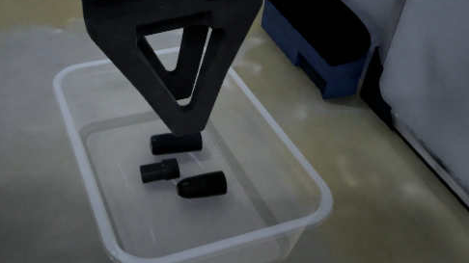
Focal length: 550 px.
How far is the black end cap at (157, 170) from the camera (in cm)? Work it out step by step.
Actual span ≈ 2.4 cm
Opposite edges: (140, 173), (179, 167)
Span in pixels = √((179 − 140)² + (173 − 167)²) = 39 px
Depth = focal length × actual span ÷ span in pixels = 550 × 2.4 ÷ 39 = 33.8 cm
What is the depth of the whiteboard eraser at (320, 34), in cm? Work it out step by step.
Actual span ≈ 6.2 cm
Opposite edges: (290, 60), (350, 9)
Span in pixels = √((350 − 290)² + (60 − 9)²) = 79 px
Depth = focal length × actual span ÷ span in pixels = 550 × 6.2 ÷ 79 = 43.2 cm
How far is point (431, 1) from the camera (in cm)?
34.4
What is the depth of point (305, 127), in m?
0.395
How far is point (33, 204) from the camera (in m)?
0.332
